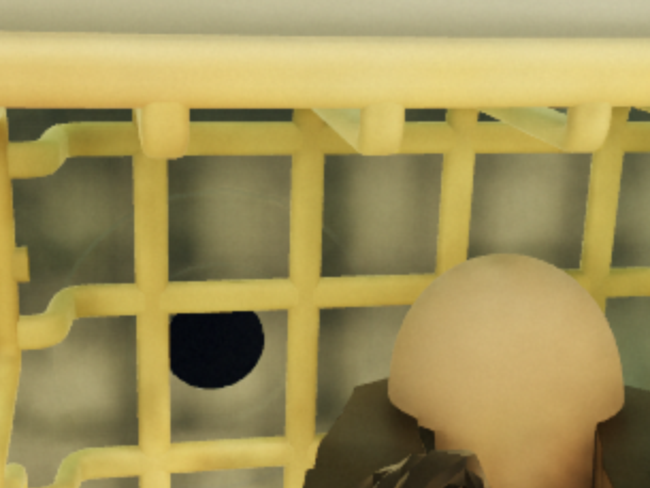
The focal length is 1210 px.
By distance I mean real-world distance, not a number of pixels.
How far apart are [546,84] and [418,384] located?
0.047m

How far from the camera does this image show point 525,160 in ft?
0.670

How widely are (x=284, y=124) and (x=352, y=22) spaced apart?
0.167 feet

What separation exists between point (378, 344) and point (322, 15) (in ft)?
0.284

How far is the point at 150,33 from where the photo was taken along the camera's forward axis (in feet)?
0.440

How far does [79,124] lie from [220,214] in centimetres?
2.9

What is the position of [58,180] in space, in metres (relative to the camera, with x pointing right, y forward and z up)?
(-0.041, 0.192, 0.010)

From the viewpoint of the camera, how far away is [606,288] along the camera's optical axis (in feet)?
0.673

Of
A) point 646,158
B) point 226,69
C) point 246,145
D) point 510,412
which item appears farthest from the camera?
point 646,158

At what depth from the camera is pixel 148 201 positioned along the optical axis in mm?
186

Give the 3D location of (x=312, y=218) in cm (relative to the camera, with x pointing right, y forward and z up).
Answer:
(-0.2, 19.2, 0.4)

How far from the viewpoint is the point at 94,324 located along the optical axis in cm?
20.2

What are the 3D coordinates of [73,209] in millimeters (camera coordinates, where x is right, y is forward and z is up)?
(-40, 194, 5)

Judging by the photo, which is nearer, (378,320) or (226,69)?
(226,69)

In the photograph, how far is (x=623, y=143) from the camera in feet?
0.646

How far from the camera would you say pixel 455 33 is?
140 mm

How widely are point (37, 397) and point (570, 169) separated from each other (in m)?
0.098

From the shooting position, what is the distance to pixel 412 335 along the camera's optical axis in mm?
164

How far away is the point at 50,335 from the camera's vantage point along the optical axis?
179mm

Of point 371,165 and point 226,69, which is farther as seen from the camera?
point 371,165

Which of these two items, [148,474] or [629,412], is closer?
[629,412]

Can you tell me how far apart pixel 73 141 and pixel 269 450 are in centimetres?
6.1

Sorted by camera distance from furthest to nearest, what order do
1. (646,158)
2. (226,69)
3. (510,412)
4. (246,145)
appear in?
(646,158) → (246,145) → (510,412) → (226,69)
